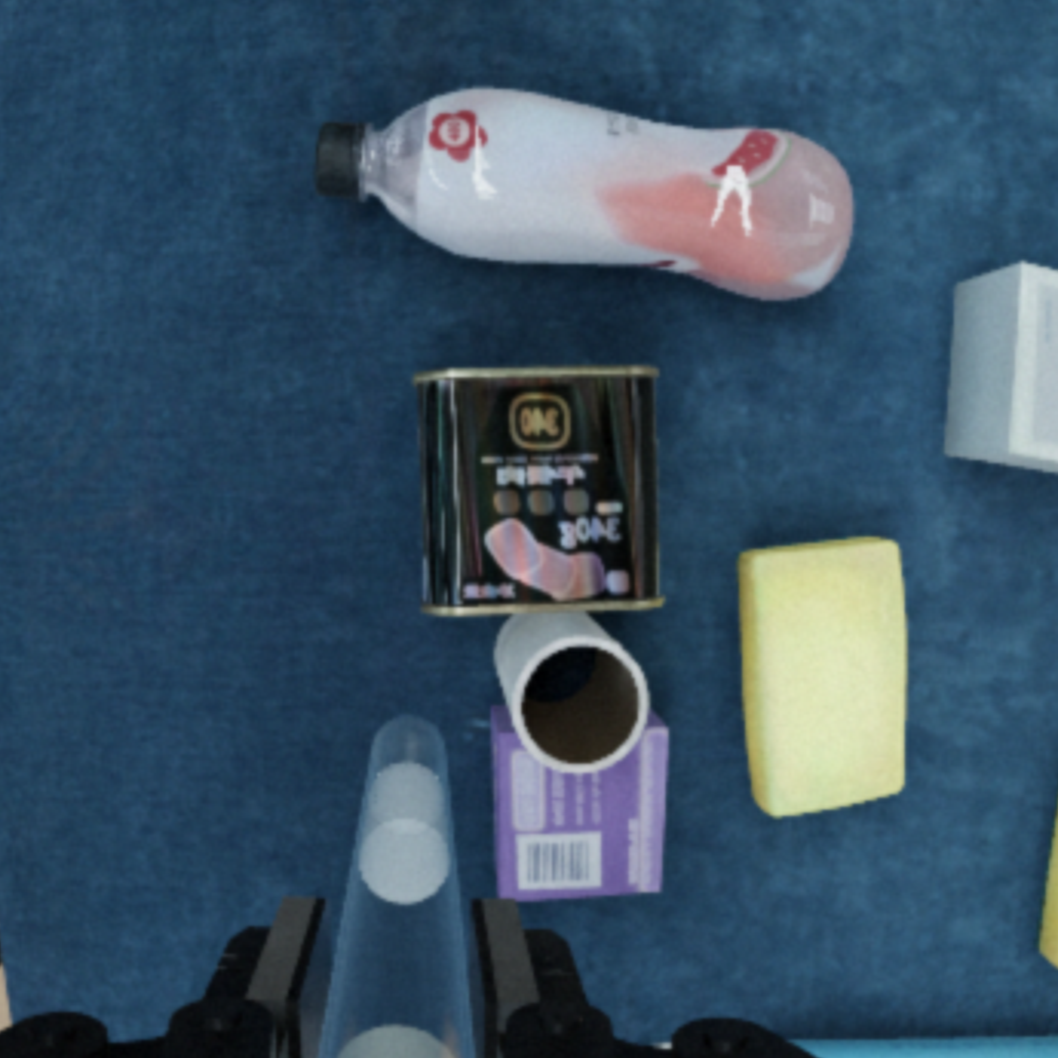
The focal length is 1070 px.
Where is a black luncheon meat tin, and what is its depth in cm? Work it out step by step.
Pixel: (553, 483)
Edge pixels: (536, 368), (543, 612)
Span in pixels = √((543 - 536)² + (612 - 368)²) = 244 px
Physical span ≈ 9.0 cm
Distance from the camera = focal length × physical span / span in pixels = 1070 × 9.0 / 244 = 39.5 cm
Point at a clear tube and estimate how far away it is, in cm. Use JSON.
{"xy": [406, 878], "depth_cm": 17.4}
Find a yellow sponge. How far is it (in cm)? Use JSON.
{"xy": [805, 685], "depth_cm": 41.6}
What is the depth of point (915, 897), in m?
0.466
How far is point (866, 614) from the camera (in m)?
0.413
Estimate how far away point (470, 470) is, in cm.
39.1
